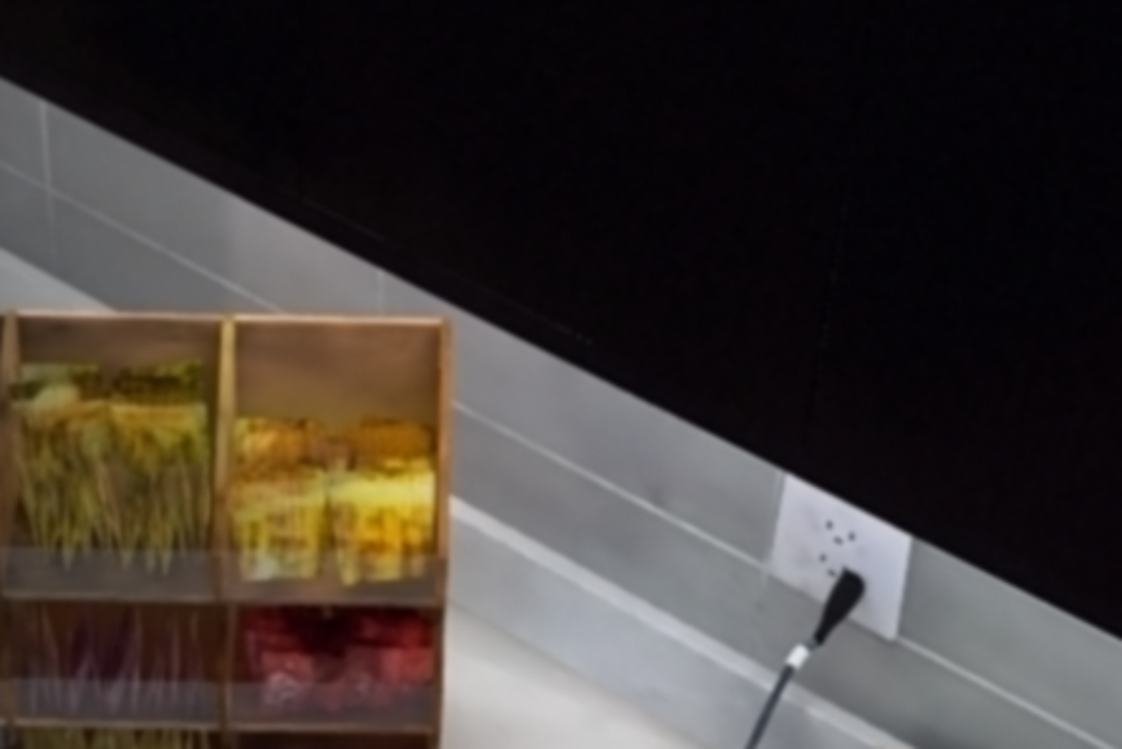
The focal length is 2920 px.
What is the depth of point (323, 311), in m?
2.54
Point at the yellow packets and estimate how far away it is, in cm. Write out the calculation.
Position in the image: (268, 500)
Endpoints: (231, 484), (436, 484)
Size in the image = 436 - 231 = 205 px
Physical size: about 15.1 cm
Distance = focal length * physical size / size in the image = 2920 * 15.1 / 205 = 215.1 cm
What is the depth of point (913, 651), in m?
2.27
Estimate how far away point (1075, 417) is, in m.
1.60
